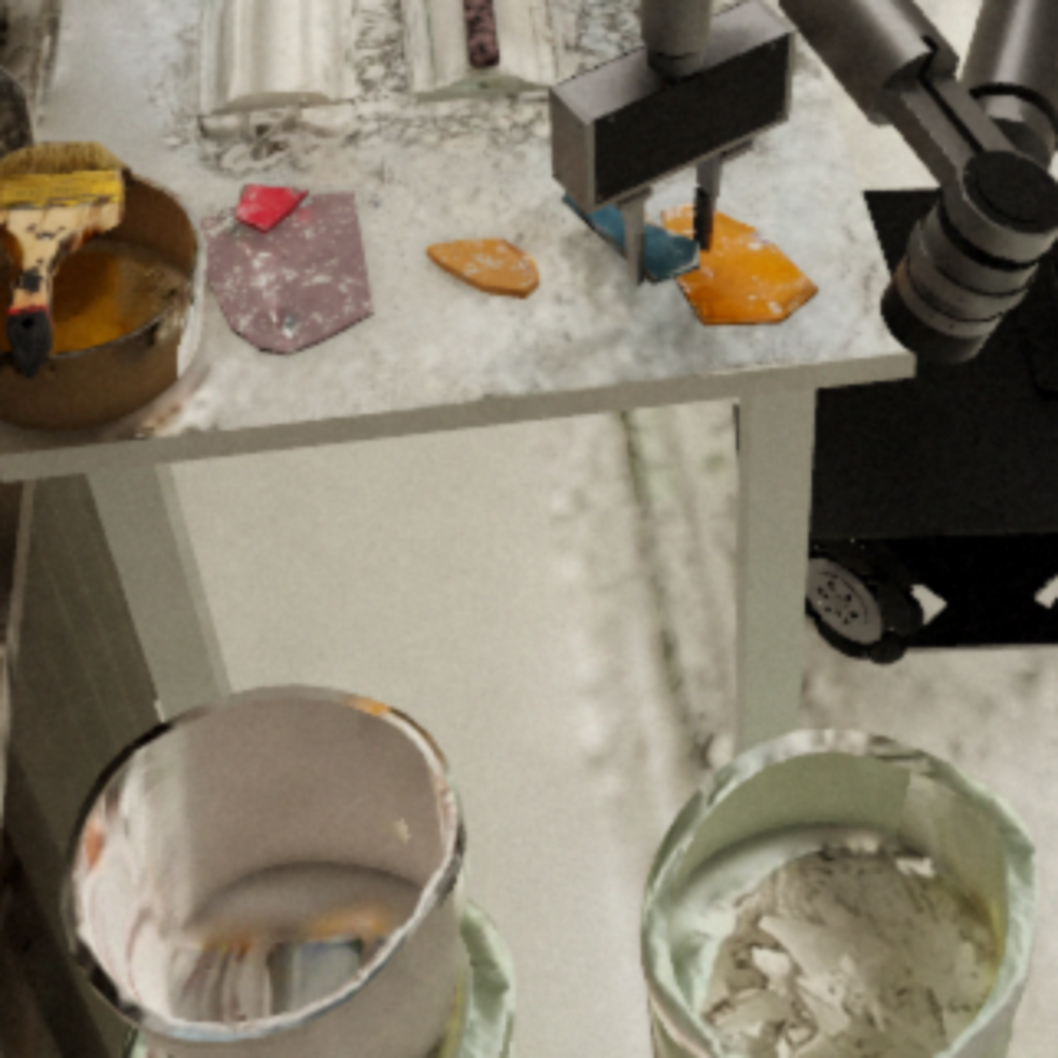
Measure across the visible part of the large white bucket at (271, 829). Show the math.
Physical span ≈ 27.5 cm
Opposite edges: (62, 870), (459, 927)
Apparent span = √((459 − 62)² + (927 − 870)²) = 401 px
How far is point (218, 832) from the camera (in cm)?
155.8
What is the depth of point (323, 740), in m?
1.512
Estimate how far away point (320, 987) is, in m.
1.531
